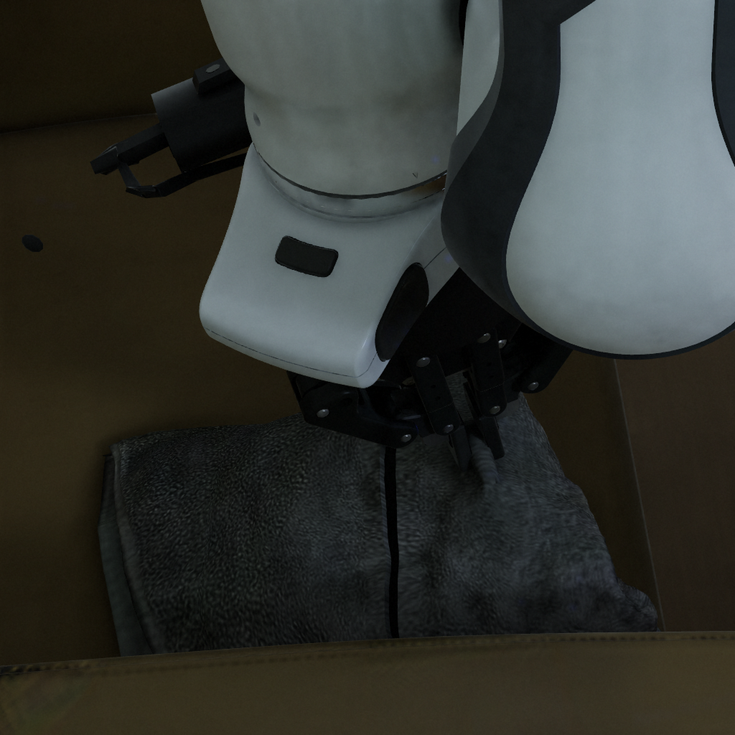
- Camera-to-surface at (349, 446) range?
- Roughly 78.2 cm
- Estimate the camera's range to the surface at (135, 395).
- Roughly 96.3 cm
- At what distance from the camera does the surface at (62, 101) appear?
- Roughly 114.2 cm
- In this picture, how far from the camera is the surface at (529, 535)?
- Roughly 71.1 cm
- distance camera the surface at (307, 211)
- Roughly 53.5 cm
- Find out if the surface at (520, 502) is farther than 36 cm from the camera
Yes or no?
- Yes
